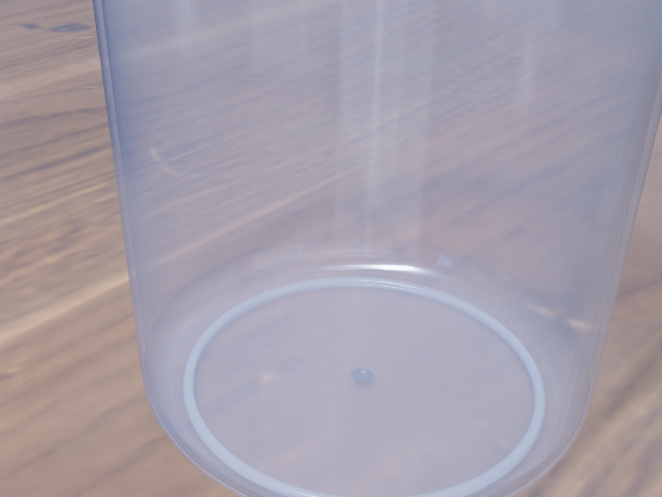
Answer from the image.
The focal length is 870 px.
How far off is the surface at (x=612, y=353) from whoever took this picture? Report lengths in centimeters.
Its depth is about 14.7 cm.

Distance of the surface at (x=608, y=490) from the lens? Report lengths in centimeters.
12.0 cm, roughly.

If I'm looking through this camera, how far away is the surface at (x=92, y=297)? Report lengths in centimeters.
Around 15.8 cm.

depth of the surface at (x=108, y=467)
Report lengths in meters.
I'd estimate 0.121 m.

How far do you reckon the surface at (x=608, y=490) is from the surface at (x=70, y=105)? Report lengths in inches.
Approximately 7.1 in.

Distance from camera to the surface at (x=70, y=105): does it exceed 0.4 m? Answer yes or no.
No

